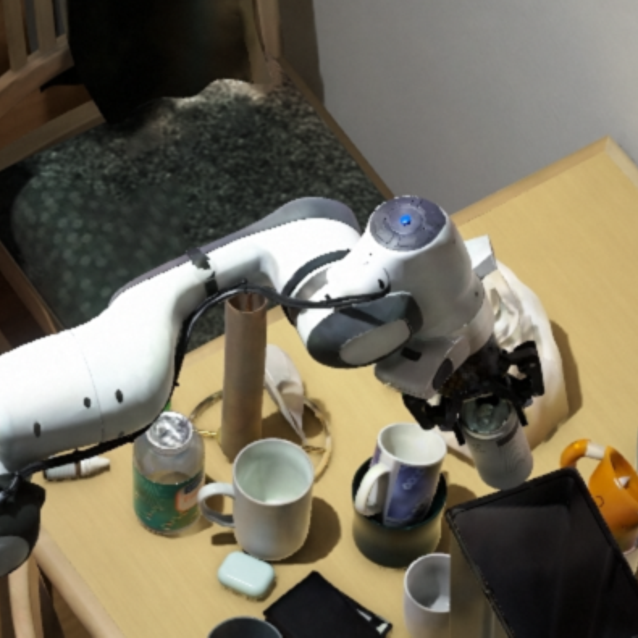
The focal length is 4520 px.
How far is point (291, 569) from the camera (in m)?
5.008
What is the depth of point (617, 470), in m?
4.922
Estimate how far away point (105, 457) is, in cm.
508.4
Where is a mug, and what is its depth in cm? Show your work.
Position in the image: (260, 532)
Edge pixels: (234, 533), (310, 457)
Span in pixels = sqrt((310 - 234)^2 + (533 - 457)^2) = 107 px
Physical span: about 12.4 cm
Distance from the camera = focal length * physical span / span in pixels = 4520 * 12.4 / 107 = 523.8 cm
